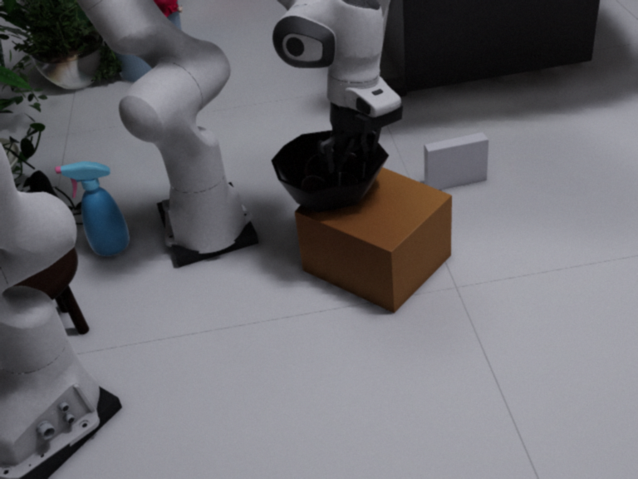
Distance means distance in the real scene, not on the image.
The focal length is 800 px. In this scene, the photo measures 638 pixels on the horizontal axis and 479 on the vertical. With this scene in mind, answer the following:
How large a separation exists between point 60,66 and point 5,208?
1.29m

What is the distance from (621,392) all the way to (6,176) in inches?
38.25

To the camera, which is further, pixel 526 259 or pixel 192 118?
pixel 526 259

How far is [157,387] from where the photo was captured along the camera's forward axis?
1.38 m

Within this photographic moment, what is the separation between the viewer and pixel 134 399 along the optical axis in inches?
53.70

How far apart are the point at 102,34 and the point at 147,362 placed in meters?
0.58

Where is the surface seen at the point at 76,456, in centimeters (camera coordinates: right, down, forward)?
(-39.1, 34.8, 128.5)

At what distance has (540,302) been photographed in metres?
1.45

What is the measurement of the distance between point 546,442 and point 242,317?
58.5 cm

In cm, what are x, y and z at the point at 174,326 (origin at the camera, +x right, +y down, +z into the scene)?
(-27.1, 16.2, 149.1)

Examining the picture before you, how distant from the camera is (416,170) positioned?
180.2 cm

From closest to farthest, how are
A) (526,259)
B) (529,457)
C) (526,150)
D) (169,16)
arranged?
(529,457) → (526,259) → (526,150) → (169,16)

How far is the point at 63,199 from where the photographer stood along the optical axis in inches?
72.67

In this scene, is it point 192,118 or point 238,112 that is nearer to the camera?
point 192,118

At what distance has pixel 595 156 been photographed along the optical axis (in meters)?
1.78

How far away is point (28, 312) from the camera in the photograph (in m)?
1.17

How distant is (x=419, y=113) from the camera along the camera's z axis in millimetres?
1986
